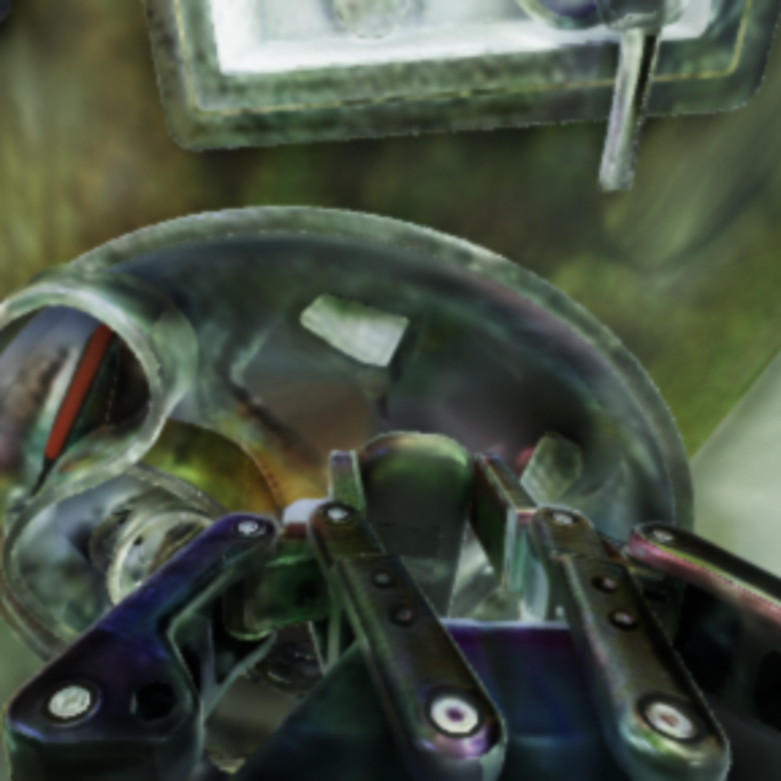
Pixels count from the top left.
[INFO] distance from fingertips to the white green flat chip: 63 millimeters
